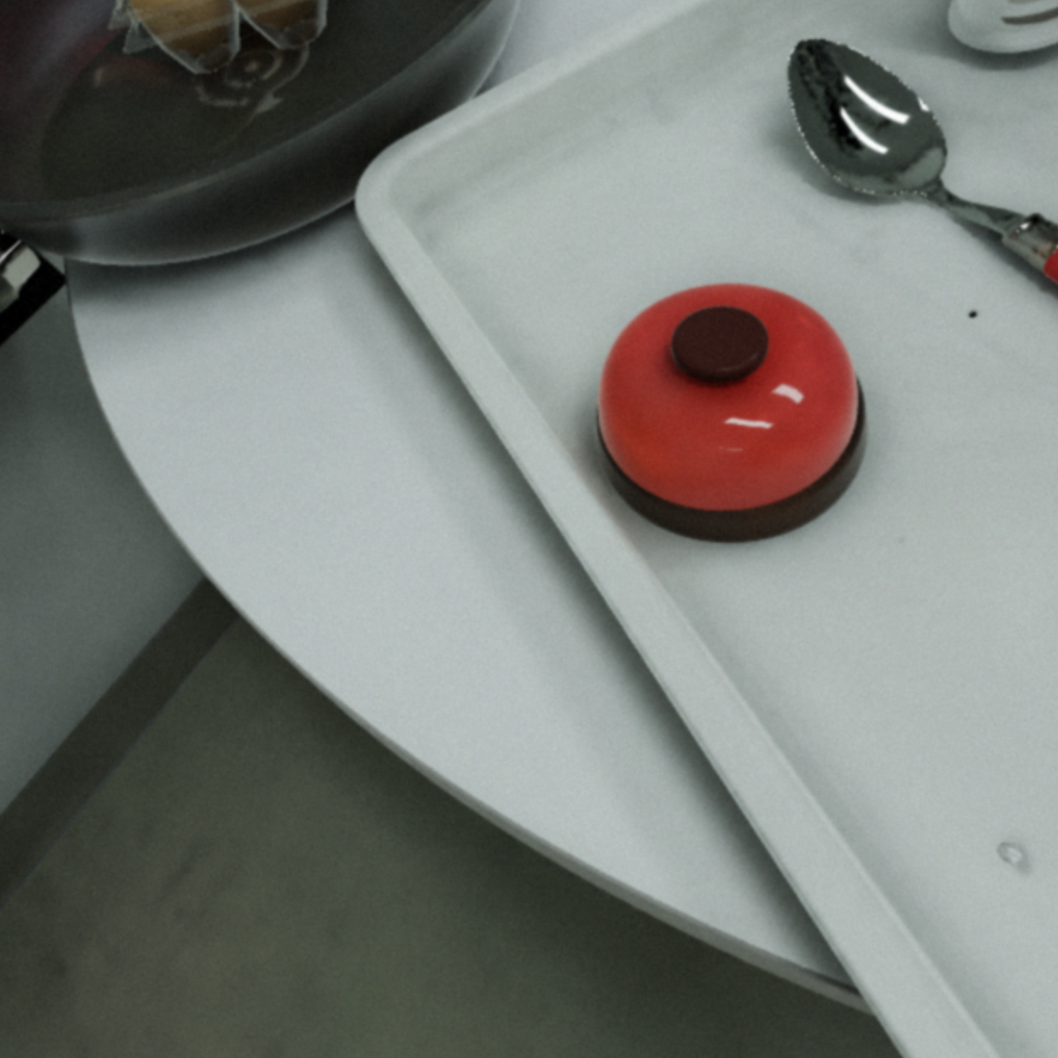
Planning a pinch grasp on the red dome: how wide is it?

About 6.8 cm.

